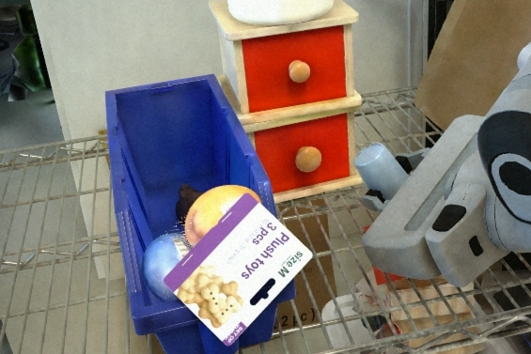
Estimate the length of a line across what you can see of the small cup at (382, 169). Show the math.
True size ≈ 4.2 cm
Edges: (364, 184), (395, 159)
Size in pixels = √((395 − 364)² + (184 − 159)²) = 40 px
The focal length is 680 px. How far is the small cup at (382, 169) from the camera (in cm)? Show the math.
Depth = focal length × true size ÷ size in pixels = 680 × 4.2 ÷ 40 = 71.4 cm
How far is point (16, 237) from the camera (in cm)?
212.5
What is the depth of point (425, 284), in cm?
107.4
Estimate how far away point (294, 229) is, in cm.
154.4
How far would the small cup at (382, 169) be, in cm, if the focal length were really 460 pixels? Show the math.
Depth = focal length × true size ÷ size in pixels = 460 × 4.2 ÷ 40 = 48.3 cm
